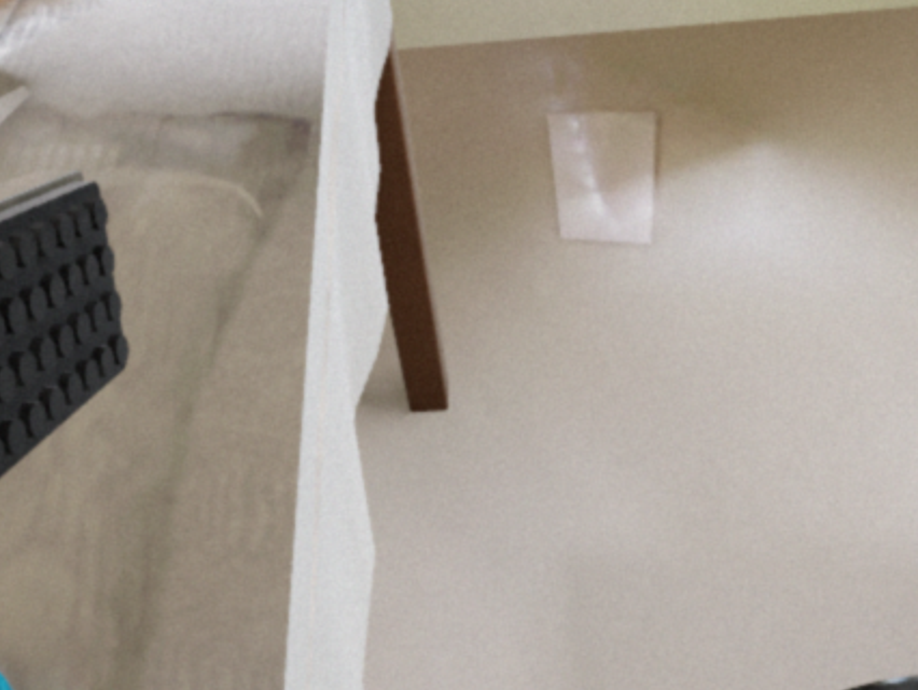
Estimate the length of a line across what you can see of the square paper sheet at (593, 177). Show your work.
Real size ≈ 14.1 cm
Edge pixels: (553, 177), (655, 177)
Size in pixels = 655 − 553 = 102 px
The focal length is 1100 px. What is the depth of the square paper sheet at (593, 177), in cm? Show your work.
Depth = focal length × real size / size in pixels = 1100 × 14.1 / 102 = 152.1 cm
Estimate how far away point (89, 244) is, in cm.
11.0
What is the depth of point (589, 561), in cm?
115.1
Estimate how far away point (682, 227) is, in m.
1.468
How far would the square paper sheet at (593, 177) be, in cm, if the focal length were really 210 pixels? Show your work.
Depth = focal length × real size / size in pixels = 210 × 14.1 / 102 = 29.0 cm
